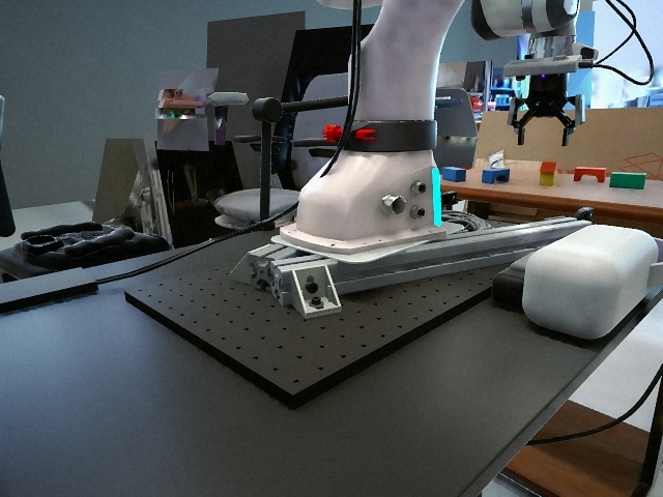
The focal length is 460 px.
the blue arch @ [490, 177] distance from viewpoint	1042 mm
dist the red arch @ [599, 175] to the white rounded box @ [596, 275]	747 mm
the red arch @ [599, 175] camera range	1018 mm
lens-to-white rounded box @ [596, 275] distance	393 mm
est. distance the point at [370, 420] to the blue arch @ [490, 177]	842 mm
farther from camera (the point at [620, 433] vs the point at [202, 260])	The point at [620, 433]
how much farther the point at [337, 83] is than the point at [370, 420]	1813 mm
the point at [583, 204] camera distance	840 mm
